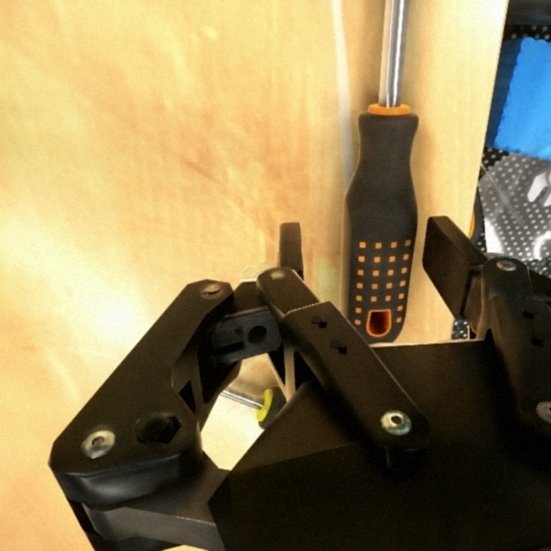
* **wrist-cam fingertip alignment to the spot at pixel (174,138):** Left by 7 cm, up by 3 cm.
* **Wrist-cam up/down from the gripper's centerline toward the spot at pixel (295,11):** Up.
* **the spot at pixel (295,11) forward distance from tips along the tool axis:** 3 cm.
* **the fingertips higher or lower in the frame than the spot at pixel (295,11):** Lower.
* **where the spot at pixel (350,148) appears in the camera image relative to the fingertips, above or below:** Above.
